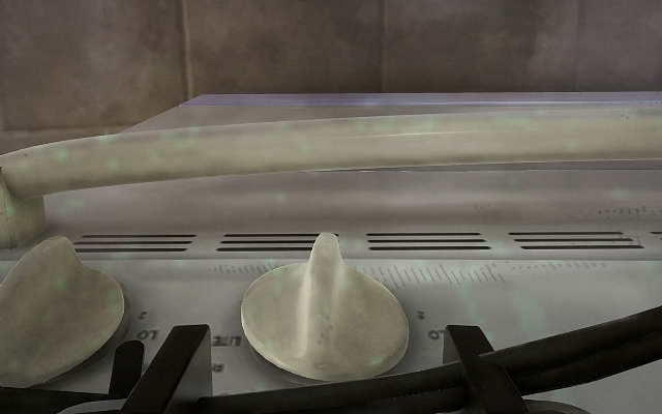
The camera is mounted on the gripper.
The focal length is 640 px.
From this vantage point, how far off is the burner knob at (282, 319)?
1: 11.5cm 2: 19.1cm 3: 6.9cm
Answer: 2
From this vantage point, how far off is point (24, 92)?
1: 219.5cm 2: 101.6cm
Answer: 2
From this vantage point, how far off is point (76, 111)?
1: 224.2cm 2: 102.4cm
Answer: 2
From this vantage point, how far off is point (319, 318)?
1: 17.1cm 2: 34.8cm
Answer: 1
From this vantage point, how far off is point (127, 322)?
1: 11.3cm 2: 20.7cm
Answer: 2
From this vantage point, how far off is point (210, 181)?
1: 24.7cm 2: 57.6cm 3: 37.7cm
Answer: 3
